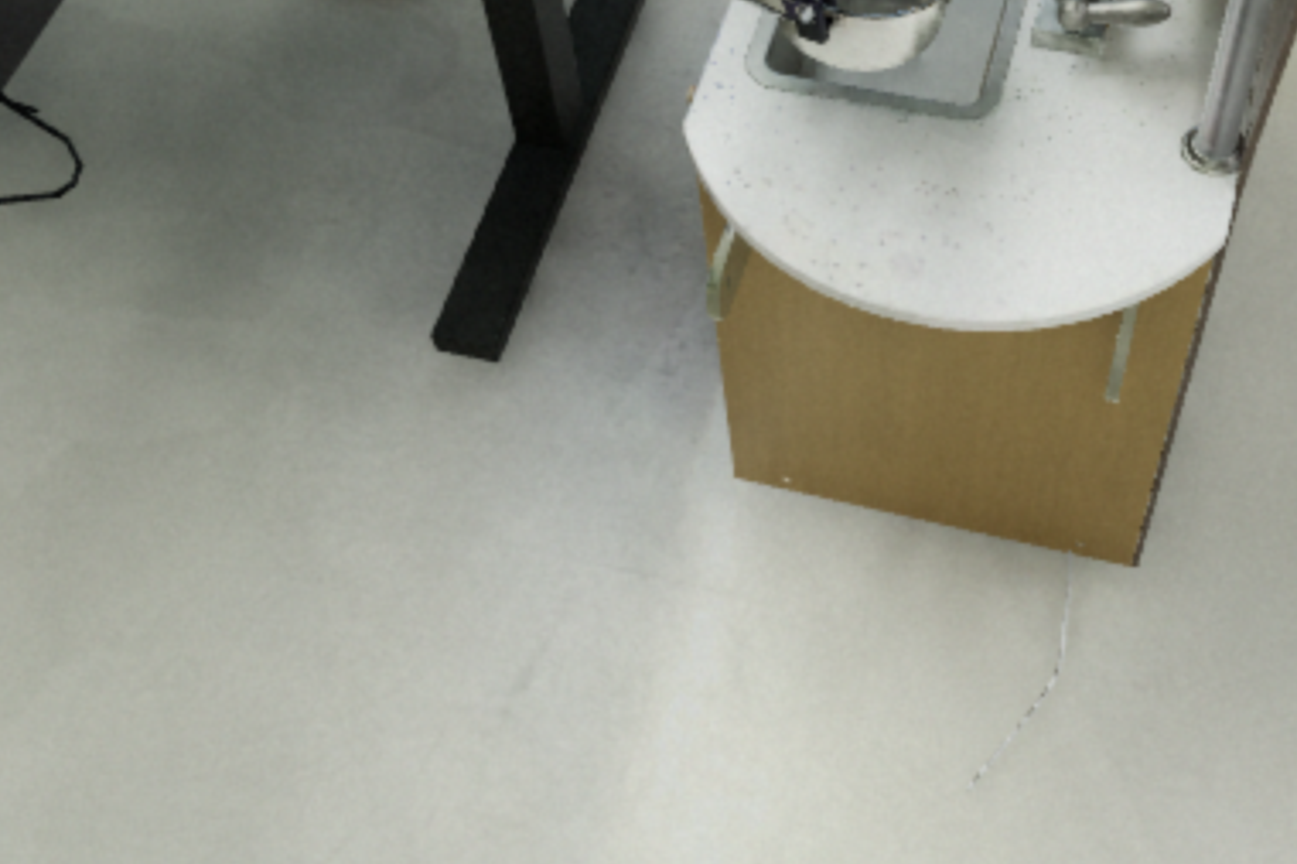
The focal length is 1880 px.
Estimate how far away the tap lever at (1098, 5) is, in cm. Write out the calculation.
Actual size ≈ 7.5 cm
Edge pixels: (1058, 5), (1169, 5)
Size in the image = 1169 - 1058 = 111 px
Distance from the camera = focal length · actual size / size in the image = 1880 · 7.5 / 111 = 127.0 cm
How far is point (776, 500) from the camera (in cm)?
181.8
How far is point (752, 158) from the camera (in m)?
1.306
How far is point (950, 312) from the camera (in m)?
1.233
